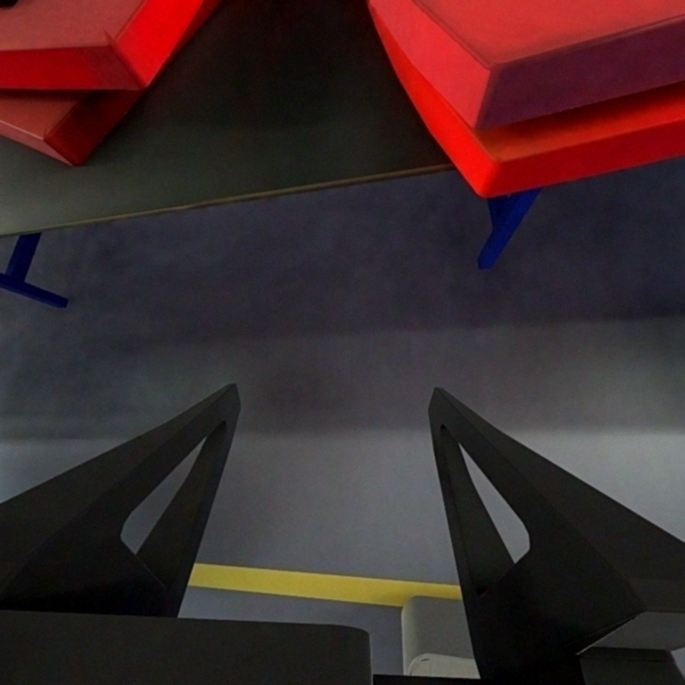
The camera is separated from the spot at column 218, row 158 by 16.9 cm.
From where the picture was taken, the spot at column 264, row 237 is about 115.9 cm away.
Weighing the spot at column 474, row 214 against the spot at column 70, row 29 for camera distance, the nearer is the spot at column 70, row 29.
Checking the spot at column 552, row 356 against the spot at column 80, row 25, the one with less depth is the spot at column 80, row 25.
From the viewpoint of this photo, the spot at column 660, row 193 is 93.3 cm away.
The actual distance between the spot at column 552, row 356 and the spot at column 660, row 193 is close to 70.2 cm.
